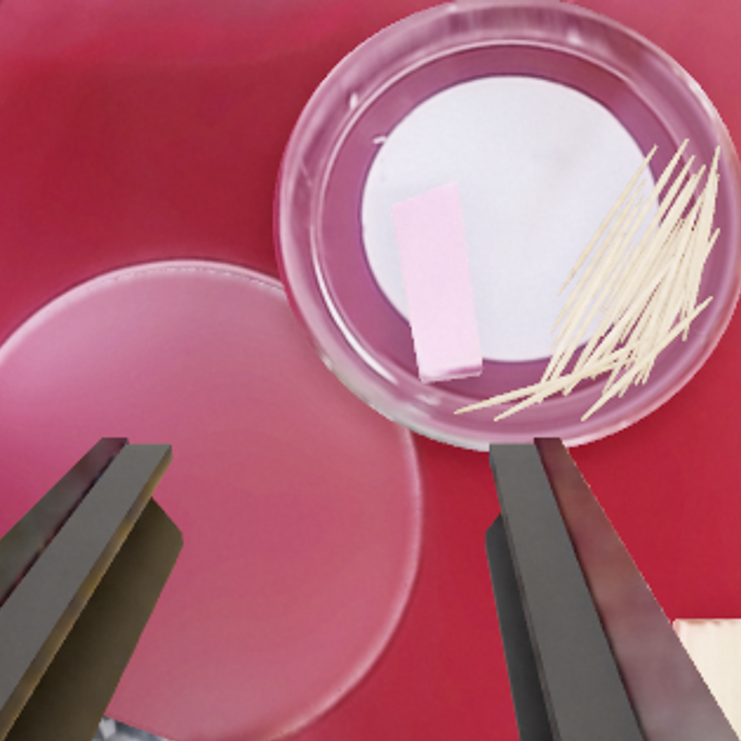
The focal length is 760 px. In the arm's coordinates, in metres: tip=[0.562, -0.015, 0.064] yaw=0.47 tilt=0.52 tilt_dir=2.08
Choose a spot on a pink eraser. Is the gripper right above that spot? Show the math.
Pink eraser: at (434, 330)
Going straight down, the gripper lands at: (370, 487)
Error right in the image ≈ 0.019 m
Error up in the image ≈ 0.046 m
Image right, in the arm's axes = (cos(yaw), sin(yaw)) = (cos(0.47), sin(0.47)) = (0.892, 0.453)
Image up, in the arm's axes = (-sin(yaw), cos(yaw)) = (-0.453, 0.892)
Move = error right × image right + error up × image up = 0.019 × (0.892, 0.453) + 0.046 × (-0.453, 0.892) = (-0.004, 0.050) m
Target = tip + move = (0.562, -0.015) + (-0.004, 0.050) = (0.558, 0.035) m
Length of the move = √((-0.004)² + 0.050²) = 0.050 m
Lined up (within 0.02 m)? 0.050 ≥ 0.02, so no
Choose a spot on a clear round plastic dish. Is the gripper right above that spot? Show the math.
Clear round plastic dish: at (478, 85)
Going straight down, the gripper lands at: (370, 487)
Error right in the image ≈ 0.034 m
Error up in the image ≈ 0.132 m
Image right, in the arm's axes = (cos(yaw), sin(yaw)) = (cos(0.47), sin(0.47)) = (0.892, 0.453)
Image up, in the arm's axes = (-sin(yaw), cos(yaw)) = (-0.453, 0.892)
Move = error right × image right + error up × image up = 0.034 × (0.892, 0.453) + 0.132 × (-0.453, 0.892) = (-0.029, 0.133) m
Target = tip + move = (0.562, -0.015) + (-0.029, 0.133) = (0.533, 0.118) m
Length of the move = √((-0.029)² + 0.133²) = 0.136 m
Lined up (within 0.02 m)? 0.136 ≥ 0.02, so no
